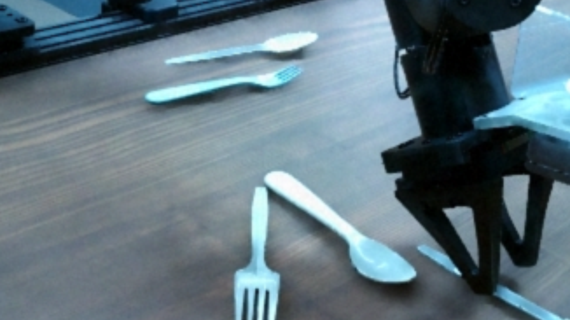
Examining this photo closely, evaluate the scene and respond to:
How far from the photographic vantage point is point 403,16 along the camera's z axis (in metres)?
0.48

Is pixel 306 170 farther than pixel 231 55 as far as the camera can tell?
No

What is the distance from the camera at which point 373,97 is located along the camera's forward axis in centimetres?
77.7

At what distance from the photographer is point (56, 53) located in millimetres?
776

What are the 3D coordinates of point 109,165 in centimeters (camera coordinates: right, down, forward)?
(-13.4, 0.4, 62.1)

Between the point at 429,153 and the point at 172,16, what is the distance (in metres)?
0.48

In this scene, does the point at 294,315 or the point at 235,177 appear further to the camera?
the point at 235,177

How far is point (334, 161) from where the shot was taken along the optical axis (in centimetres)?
65.7

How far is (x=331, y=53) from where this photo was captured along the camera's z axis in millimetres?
868

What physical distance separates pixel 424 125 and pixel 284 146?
0.20 meters

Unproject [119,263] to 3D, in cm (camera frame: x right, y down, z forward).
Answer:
(-10.5, 6.5, 51.6)

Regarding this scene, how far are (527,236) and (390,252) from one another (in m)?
0.09

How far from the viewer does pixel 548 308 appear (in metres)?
0.51

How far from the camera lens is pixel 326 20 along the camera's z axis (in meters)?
0.96

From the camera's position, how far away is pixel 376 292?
51.2cm

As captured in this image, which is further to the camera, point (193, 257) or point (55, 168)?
point (55, 168)
